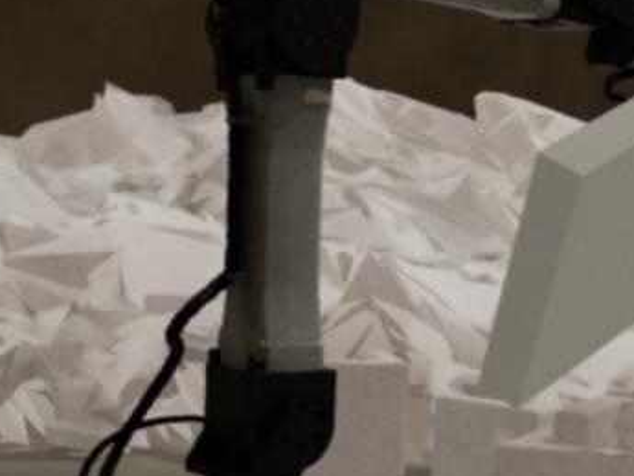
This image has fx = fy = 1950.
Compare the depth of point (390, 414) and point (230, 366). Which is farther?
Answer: Point (390, 414).
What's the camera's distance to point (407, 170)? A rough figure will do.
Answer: 321 centimetres.
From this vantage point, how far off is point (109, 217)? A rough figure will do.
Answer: 212 centimetres.
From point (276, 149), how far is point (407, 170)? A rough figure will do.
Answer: 194 centimetres.
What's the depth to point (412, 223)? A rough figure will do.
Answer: 282 centimetres.
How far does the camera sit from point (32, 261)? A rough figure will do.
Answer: 207 centimetres.
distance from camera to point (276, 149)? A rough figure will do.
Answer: 128 centimetres.
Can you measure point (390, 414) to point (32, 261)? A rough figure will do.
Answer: 53 centimetres.
